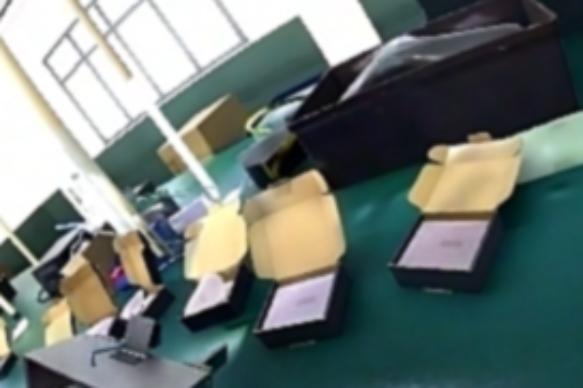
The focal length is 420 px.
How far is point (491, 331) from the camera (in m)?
0.339
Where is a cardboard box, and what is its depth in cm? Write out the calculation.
Location: (133, 254)
Edges: (127, 231), (162, 316)
Apparent size = √((162 - 127)² + (316 - 231)²) = 92 px
Physical size ≈ 17.7 cm
Distance from the camera = focal length · physical size / apparent size = 420 · 17.7 / 92 = 80.8 cm
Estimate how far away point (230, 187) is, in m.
1.135
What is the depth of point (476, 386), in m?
0.307
